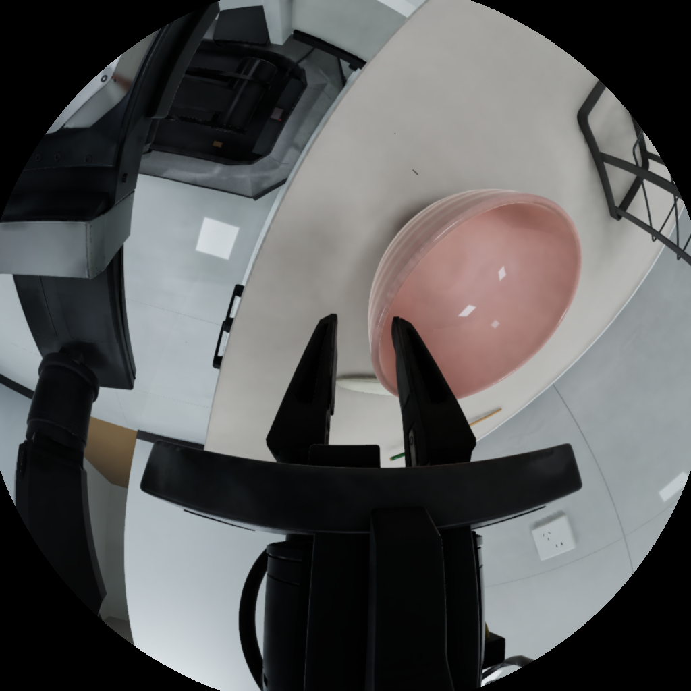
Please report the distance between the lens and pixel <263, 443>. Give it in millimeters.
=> Approx. 325 millimeters
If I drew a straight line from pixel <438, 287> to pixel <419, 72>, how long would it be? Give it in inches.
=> Approx. 5.9 inches
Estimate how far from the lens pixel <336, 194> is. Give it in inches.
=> Approx. 5.0 inches
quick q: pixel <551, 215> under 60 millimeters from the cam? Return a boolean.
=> False
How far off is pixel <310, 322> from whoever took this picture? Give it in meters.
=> Approx. 0.190 meters
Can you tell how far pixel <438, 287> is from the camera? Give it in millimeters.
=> Approx. 179 millimeters
